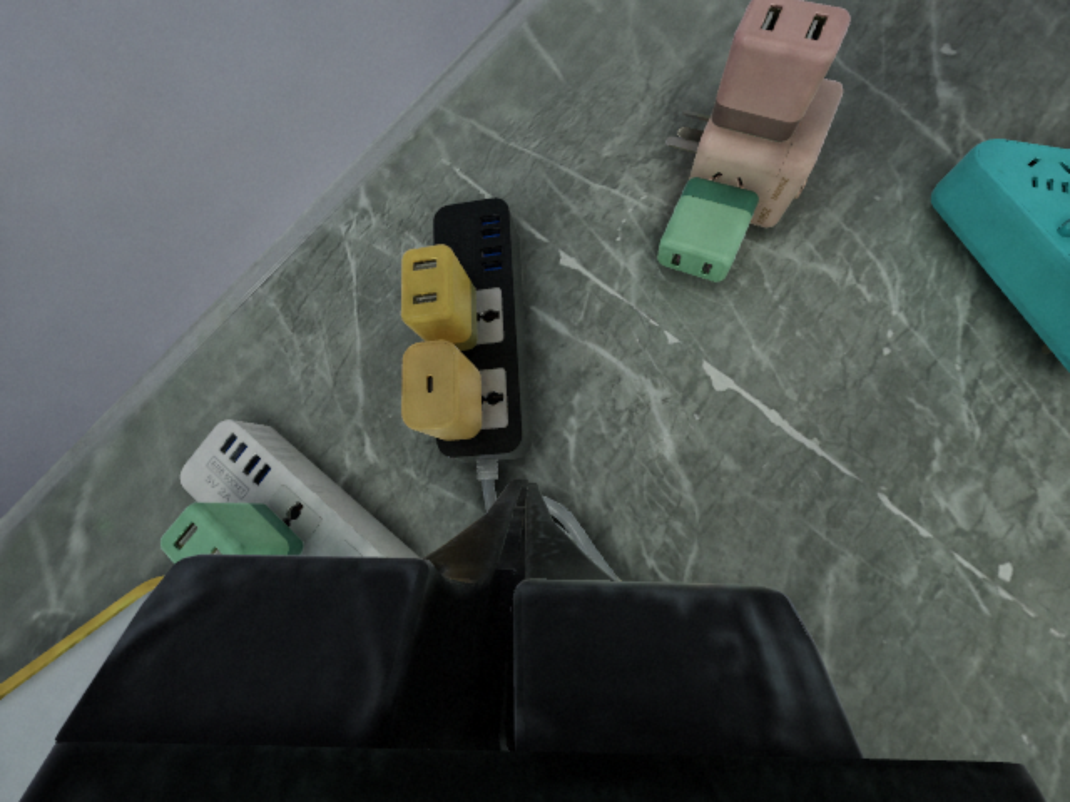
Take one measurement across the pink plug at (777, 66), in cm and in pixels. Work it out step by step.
True span ≈ 4.0 cm
Edges: (729, 52), (822, 79)
Apparent span = √((822 - 729)² + (79 - 52)²) = 97 px
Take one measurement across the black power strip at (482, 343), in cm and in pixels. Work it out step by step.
True span ≈ 17.0 cm
Edges: (480, 200), (484, 479)
Apparent span = √((484 - 480)² + (479 - 200)²) = 279 px
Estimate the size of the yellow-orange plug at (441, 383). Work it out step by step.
True span ≈ 5.0 cm
Edges: (441, 339), (441, 439)
Apparent span = 439 - 339 = 100 px
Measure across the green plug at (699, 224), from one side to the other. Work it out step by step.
True span ≈ 4.0 cm
Edges: (673, 213), (740, 242)
Apparent span = √((740 - 673)² + (242 - 213)²) = 73 px
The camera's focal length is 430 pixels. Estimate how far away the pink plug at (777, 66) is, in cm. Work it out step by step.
Depth = focal length · true span / apparent span = 430 · 4.0 / 97 = 17.7 cm
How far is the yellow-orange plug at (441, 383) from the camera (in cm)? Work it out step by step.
Depth = focal length · true span / apparent span = 430 · 5.0 / 100 = 21.5 cm
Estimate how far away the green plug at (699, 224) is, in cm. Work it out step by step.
Depth = focal length · true span / apparent span = 430 · 4.0 / 73 = 23.6 cm
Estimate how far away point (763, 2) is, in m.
0.179
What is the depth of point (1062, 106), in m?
0.256
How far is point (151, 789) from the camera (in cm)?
2.3
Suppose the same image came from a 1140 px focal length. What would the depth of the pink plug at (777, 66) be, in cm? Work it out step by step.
Depth = focal length · true span / apparent span = 1140 · 4.0 / 97 = 47.0 cm
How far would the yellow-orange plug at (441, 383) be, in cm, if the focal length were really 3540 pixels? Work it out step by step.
Depth = focal length · true span / apparent span = 3540 · 5.0 / 100 = 177.0 cm
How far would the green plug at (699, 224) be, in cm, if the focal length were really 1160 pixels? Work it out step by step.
Depth = focal length · true span / apparent span = 1160 · 4.0 / 73 = 63.6 cm
